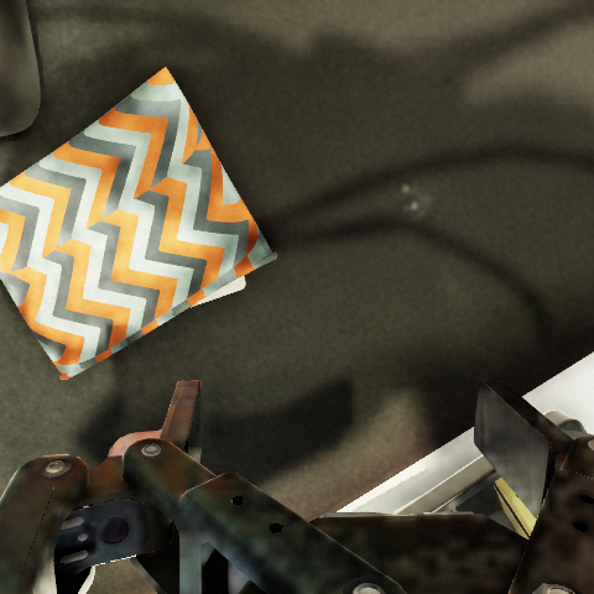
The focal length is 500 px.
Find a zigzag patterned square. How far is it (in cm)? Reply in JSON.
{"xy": [77, 232], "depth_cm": 19.2}
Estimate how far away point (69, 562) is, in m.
0.100
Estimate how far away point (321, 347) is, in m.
0.210
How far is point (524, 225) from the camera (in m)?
0.197
